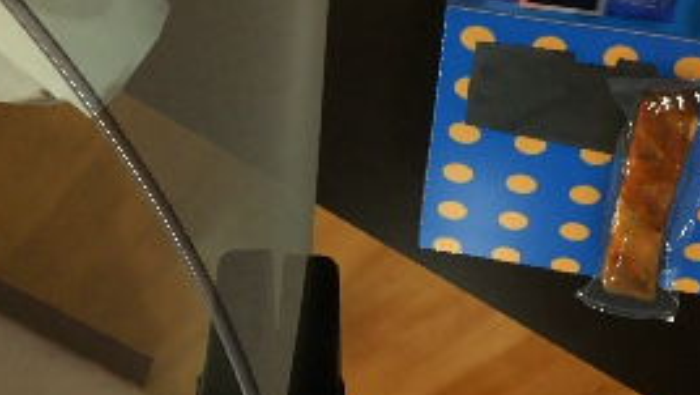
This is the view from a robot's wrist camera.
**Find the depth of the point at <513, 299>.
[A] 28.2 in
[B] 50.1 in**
[A] 28.2 in

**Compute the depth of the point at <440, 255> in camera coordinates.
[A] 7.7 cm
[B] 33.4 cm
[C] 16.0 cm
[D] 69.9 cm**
[D] 69.9 cm

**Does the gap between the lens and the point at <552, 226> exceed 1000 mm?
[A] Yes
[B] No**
[B] No

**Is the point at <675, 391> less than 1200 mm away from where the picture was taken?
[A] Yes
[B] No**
[A] Yes

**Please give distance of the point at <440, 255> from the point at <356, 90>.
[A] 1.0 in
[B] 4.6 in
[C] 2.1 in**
[B] 4.6 in

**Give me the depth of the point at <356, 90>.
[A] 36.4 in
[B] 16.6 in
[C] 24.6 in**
[C] 24.6 in

